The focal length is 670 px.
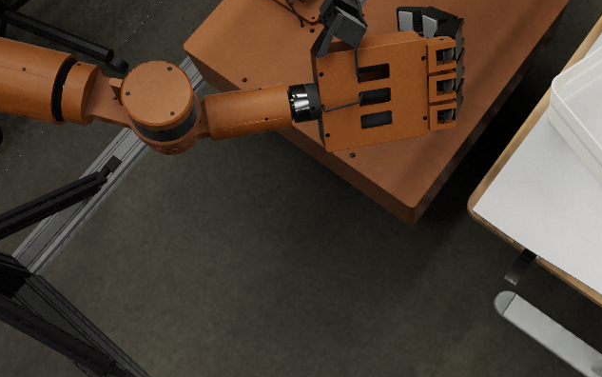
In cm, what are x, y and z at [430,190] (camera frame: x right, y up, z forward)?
(26.3, -0.5, 134.7)

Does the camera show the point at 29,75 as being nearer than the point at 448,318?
Yes

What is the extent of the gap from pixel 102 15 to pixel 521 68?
1.156 m

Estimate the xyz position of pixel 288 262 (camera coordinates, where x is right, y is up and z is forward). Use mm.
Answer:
(-28, -176, 1626)

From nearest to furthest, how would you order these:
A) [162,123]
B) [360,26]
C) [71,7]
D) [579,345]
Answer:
[162,123] → [360,26] → [579,345] → [71,7]

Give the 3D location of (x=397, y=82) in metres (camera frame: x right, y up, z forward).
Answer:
(0.107, 0.118, 0.738)

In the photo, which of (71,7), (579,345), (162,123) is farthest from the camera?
(71,7)

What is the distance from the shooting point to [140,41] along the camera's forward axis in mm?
1860

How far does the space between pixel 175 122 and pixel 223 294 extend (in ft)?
3.402

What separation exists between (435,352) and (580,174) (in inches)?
27.93

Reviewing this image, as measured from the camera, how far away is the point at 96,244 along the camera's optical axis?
1.711 metres

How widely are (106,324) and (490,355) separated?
90.1cm

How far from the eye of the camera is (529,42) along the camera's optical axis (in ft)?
4.483

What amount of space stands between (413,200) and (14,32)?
4.146 ft

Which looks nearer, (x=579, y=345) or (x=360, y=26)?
(x=360, y=26)

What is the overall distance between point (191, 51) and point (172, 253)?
19.77 inches

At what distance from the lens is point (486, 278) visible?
5.071ft

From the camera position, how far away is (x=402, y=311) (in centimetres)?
155.3

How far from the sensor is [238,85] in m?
1.434

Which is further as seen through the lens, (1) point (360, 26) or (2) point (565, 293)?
(2) point (565, 293)

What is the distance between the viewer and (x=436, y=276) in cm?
156.4

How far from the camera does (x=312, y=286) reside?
1.602m

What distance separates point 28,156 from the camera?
5.929 feet
